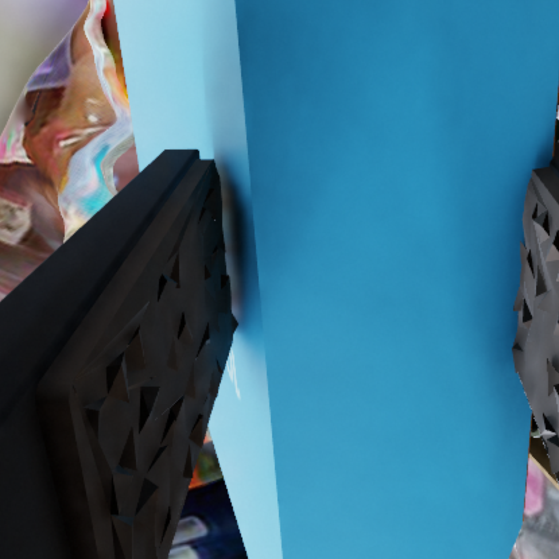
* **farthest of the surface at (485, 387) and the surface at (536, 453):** The surface at (536, 453).
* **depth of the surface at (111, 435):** 4.7 cm.
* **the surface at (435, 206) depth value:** 6.9 cm.
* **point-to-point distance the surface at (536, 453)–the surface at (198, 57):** 11.5 cm.
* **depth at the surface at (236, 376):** 10.0 cm.
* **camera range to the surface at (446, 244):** 7.2 cm.
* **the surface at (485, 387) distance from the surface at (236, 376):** 3.6 cm.
